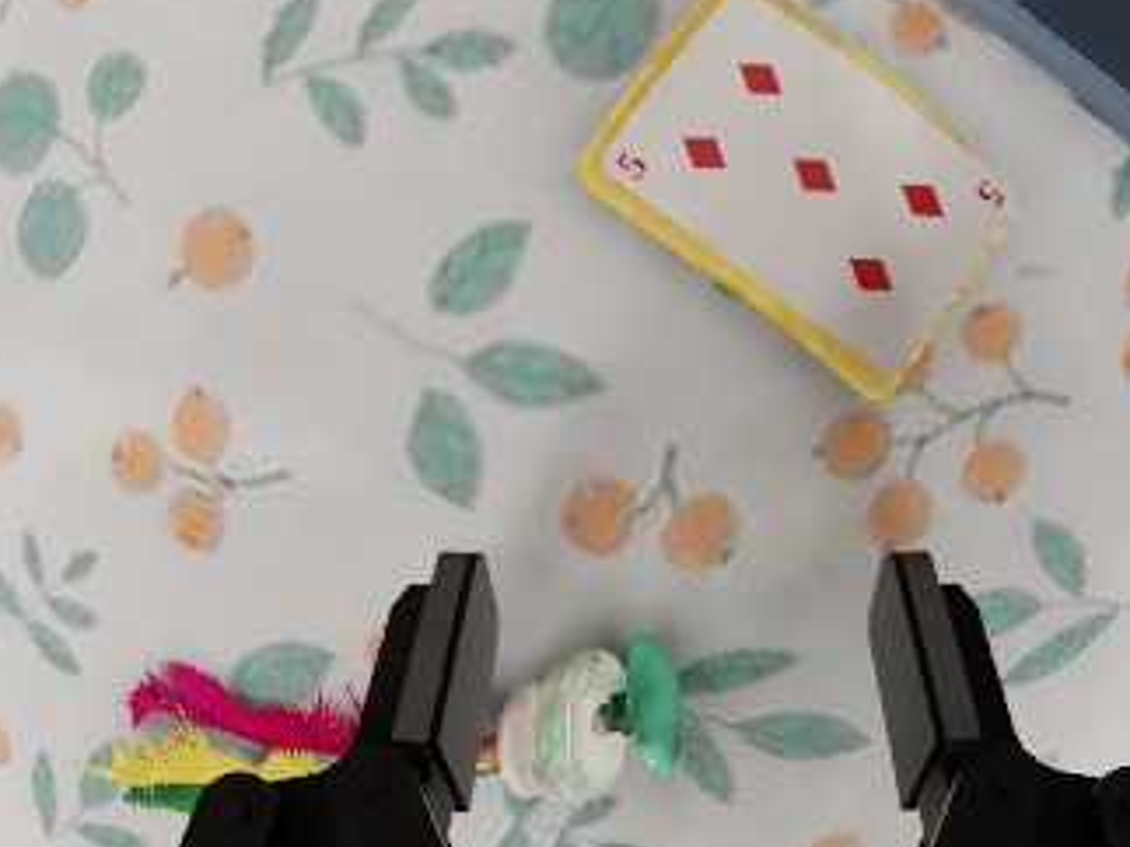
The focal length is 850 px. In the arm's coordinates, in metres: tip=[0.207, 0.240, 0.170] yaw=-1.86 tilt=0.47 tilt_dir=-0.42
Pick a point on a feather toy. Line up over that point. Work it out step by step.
Feather toy: at (540, 747)
Spot straight below the gripper: (657, 451)
Error right in the picture ≈ -0.034 m
Error up in the picture ≈ -0.072 m
Picture right, in the arm's axes = (cos(yaw), sin(yaw)) = (cos(-1.86), sin(-1.86)) = (-0.285, -0.958)
Picture up, in the arm's axes = (-sin(yaw), cos(yaw)) = (0.958, -0.285)
Move = error right × picture right + error up × picture up = -0.034 × (-0.285, -0.958) + (-0.072) × (0.958, -0.285) = (-0.059, 0.053) m
Target = tip + move = (0.207, 0.240) + (-0.059, 0.053) = (0.148, 0.293) m
Distance to move = √((-0.059)² + 0.053²) = 0.079 m
Already lined up (within 0.02 m)? 0.079 ≥ 0.02, so no
